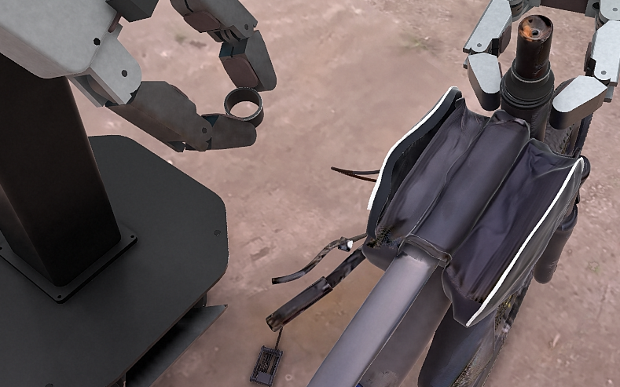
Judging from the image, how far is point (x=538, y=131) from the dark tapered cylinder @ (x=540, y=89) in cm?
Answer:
7.0 centimetres.
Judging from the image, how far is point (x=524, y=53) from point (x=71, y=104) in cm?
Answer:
63.7 centimetres.
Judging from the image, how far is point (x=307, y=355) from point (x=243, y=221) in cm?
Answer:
39.0 centimetres.
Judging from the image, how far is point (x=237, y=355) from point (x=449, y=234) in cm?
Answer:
83.0 centimetres.
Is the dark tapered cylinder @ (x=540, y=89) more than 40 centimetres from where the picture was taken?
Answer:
Yes.
